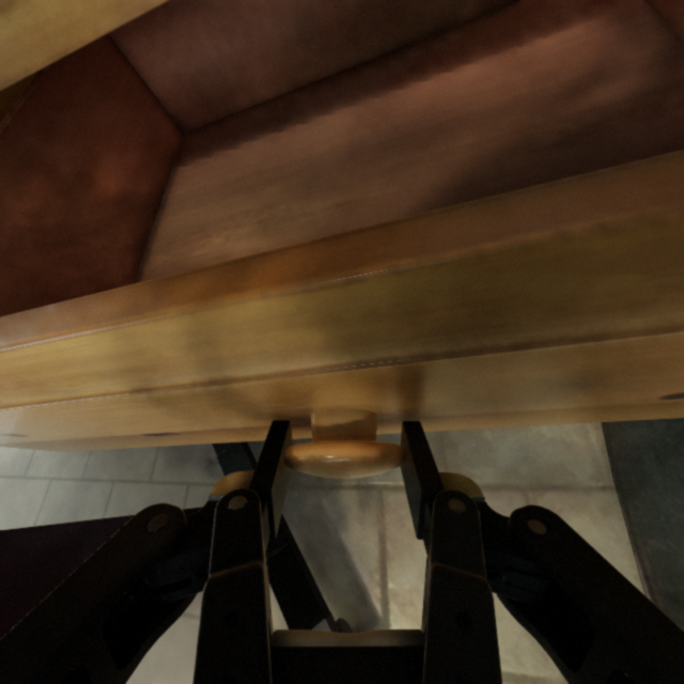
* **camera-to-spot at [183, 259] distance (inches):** 12
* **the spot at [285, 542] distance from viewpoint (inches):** 25
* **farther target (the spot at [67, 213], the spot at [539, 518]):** spot at [67, 213]
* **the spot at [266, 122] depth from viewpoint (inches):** 14
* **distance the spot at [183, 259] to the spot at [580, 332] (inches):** 13
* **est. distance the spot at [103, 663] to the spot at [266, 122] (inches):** 17
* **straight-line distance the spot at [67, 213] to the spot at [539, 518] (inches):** 14
